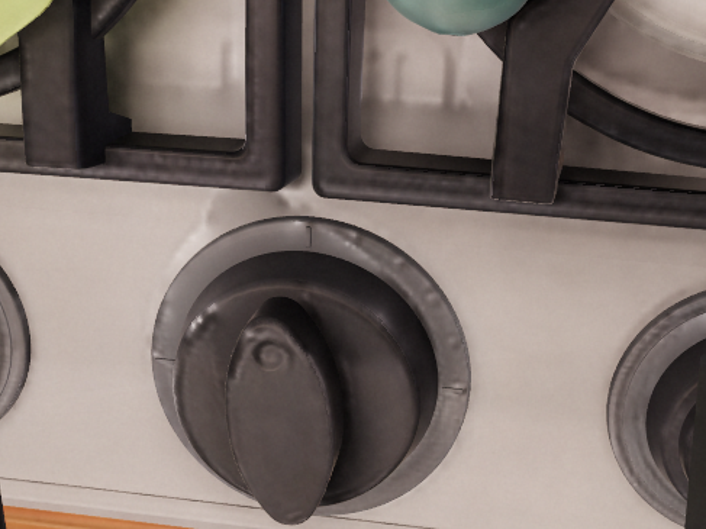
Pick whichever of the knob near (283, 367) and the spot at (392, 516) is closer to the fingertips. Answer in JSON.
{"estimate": "knob near (283, 367)"}
